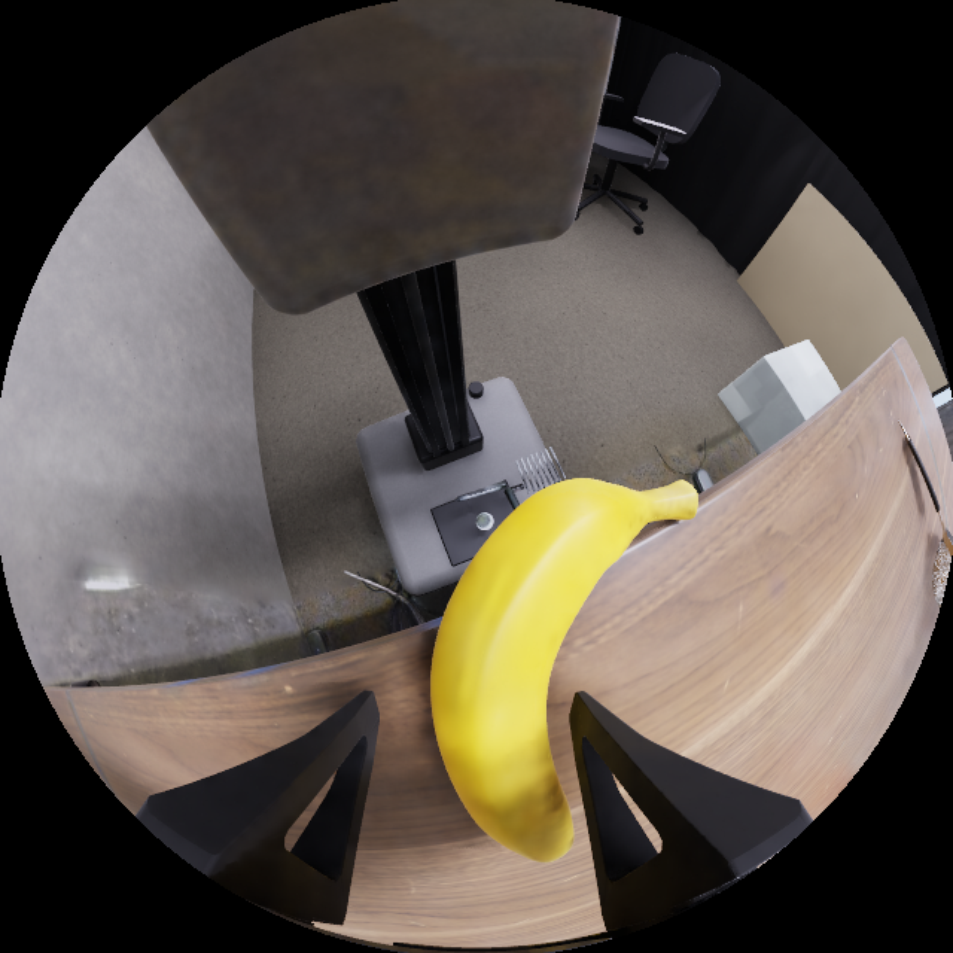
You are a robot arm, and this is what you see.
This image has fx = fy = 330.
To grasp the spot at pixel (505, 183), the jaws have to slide right.
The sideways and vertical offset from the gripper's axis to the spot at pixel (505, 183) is 1.3 centimeters right and 18.7 centimeters up.
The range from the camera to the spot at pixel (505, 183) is 9.9 centimeters.
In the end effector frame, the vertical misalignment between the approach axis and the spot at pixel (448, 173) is 18.3 centimeters up.
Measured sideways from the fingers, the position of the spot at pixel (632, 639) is 6.2 centimeters right.
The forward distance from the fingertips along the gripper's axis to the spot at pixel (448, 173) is 3.5 centimeters.
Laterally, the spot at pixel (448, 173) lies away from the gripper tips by 1.0 centimeters left.
